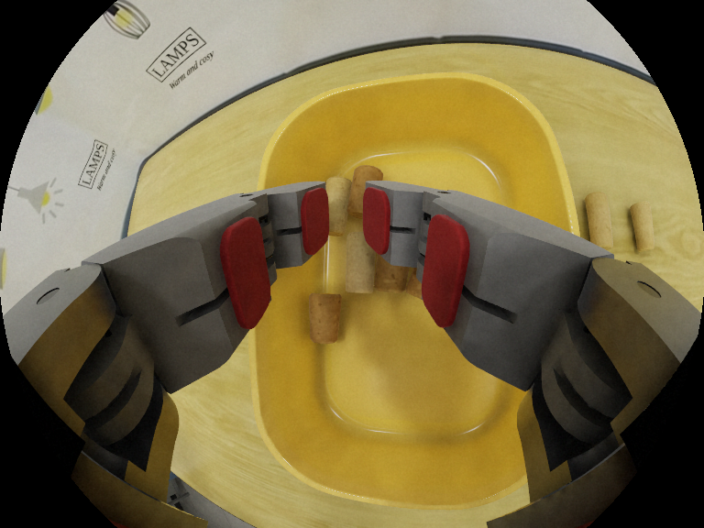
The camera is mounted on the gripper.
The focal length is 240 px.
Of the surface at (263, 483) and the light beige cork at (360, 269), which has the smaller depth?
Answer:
The light beige cork at (360, 269)
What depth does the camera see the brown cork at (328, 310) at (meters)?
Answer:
0.153 m
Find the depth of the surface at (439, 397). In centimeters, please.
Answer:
14.3 cm
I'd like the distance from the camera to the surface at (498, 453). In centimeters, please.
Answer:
9.6 cm
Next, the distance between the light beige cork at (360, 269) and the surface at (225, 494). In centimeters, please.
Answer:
36.8 cm
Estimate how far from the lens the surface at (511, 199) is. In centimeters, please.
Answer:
13.7 cm
